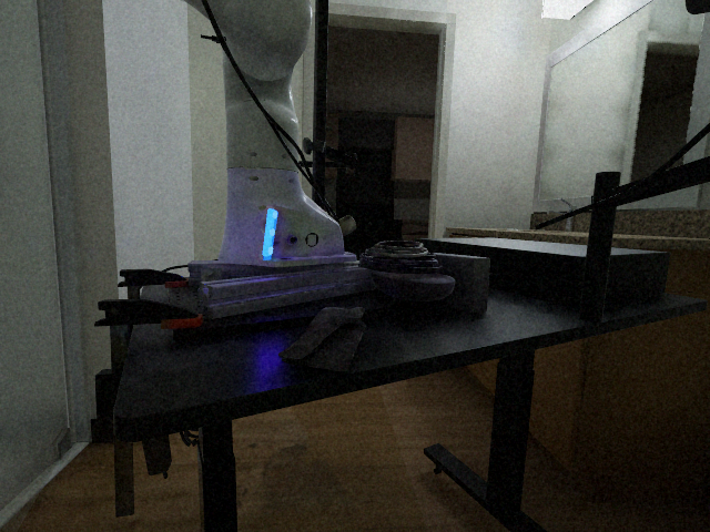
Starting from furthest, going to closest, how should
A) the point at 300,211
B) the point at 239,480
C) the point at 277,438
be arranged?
the point at 277,438 > the point at 239,480 > the point at 300,211

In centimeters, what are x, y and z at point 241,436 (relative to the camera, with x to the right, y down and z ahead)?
(-46.3, 69.4, 146.0)

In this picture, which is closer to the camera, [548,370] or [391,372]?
[391,372]

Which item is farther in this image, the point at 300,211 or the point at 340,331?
the point at 300,211

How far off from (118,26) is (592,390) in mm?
2034

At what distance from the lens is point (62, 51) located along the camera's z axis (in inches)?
47.55

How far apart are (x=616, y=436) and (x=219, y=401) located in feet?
4.385

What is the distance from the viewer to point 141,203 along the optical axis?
1.486 m

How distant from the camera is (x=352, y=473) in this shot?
4.143 feet

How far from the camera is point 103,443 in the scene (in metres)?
1.385

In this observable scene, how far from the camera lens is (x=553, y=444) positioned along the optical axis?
1.214 meters

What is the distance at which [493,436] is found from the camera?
101.3cm

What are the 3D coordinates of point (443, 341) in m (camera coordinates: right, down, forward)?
(0.106, 0.091, 0.429)

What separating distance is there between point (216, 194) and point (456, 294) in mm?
1853

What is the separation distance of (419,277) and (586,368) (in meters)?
0.874

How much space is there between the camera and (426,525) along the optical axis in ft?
3.463

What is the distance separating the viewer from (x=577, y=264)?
608 mm
